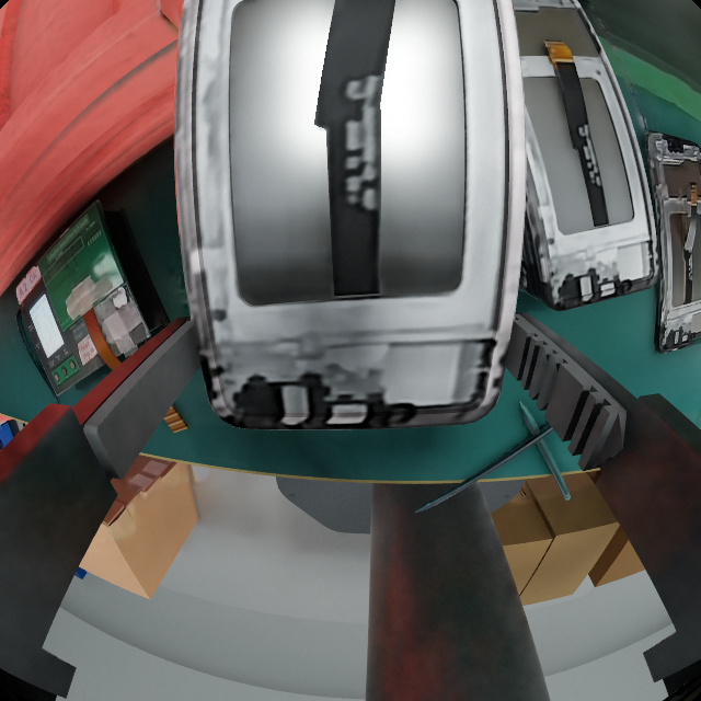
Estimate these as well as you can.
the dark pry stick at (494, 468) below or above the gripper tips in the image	Below.
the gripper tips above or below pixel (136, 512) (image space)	Above.
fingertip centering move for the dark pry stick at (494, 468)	Right by 0.102 m and down by 0.137 m.
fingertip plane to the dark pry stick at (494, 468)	0.082 m.
